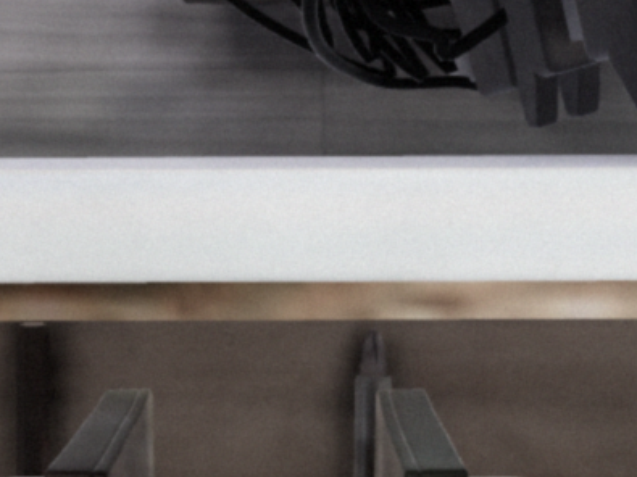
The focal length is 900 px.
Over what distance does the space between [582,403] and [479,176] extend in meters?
0.136

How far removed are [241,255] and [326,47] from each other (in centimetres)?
19.0

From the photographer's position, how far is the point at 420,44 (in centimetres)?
37.7

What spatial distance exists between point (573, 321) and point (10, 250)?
0.165 meters

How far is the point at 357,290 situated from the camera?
0.168m

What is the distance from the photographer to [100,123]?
932mm

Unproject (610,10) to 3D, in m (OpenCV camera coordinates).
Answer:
(0.061, -0.048, 0.193)

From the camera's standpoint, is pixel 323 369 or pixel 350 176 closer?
pixel 350 176

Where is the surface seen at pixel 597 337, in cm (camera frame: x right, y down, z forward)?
(7.8, 2.8, 25.3)

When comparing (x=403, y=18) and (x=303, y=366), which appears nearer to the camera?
(x=303, y=366)

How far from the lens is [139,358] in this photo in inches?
9.85

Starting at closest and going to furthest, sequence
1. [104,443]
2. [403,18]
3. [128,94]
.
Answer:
1. [104,443]
2. [403,18]
3. [128,94]

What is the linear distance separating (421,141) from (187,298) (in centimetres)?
79.5

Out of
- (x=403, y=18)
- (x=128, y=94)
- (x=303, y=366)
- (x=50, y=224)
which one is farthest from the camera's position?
(x=128, y=94)

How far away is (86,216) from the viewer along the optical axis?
0.141 m

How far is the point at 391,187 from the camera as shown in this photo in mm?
142

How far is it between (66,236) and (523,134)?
2.786 ft

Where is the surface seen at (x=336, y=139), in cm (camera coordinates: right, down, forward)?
(1.8, -10.3, 94.0)

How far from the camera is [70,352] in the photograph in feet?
0.818

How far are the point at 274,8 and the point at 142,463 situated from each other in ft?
2.772

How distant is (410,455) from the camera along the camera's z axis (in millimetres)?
109

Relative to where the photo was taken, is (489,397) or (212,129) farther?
(212,129)

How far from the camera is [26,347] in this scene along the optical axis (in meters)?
0.239
